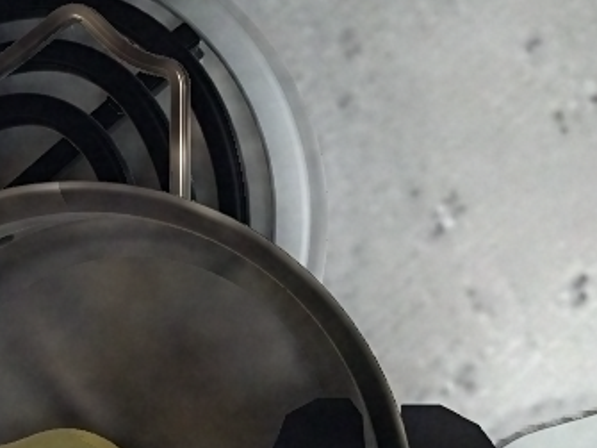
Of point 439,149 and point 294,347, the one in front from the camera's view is point 294,347.
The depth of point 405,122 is 7.4 in.
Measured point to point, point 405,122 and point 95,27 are 3.2 in apart.
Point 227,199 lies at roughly 6.7 in from the camera.
